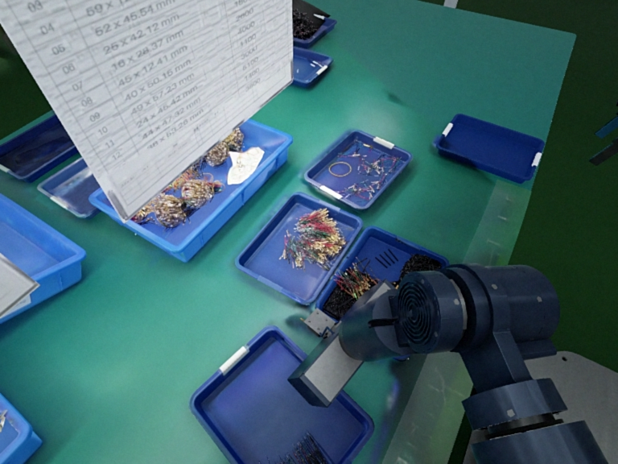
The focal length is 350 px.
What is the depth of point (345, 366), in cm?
38.9
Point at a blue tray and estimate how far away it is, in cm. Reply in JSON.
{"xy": [274, 419], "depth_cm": 50.6}
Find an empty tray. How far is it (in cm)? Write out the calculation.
Position in the image: (504, 150)
Edges: (445, 130), (537, 164)
Size in pixels = sqrt((537 - 445)**2 + (164 - 130)**2) = 98 px
Actual size ~ 21.8 cm
Distance from the camera = focal length * actual size / size in pixels = 350 * 21.8 / 98 = 77.9 cm
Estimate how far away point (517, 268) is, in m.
0.290
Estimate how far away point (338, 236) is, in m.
0.683
